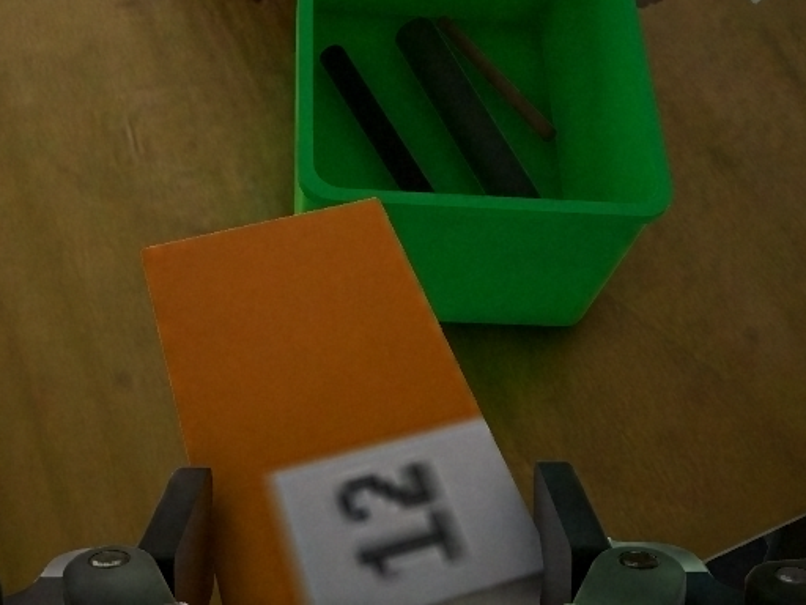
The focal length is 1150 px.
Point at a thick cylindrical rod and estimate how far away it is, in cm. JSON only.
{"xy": [446, 73], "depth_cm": 40.3}
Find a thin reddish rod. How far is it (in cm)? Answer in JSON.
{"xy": [547, 136], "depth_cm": 40.8}
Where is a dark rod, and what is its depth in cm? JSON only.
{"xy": [408, 177], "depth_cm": 38.5}
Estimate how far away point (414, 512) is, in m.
0.19
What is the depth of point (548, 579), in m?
0.18
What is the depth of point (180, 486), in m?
0.18
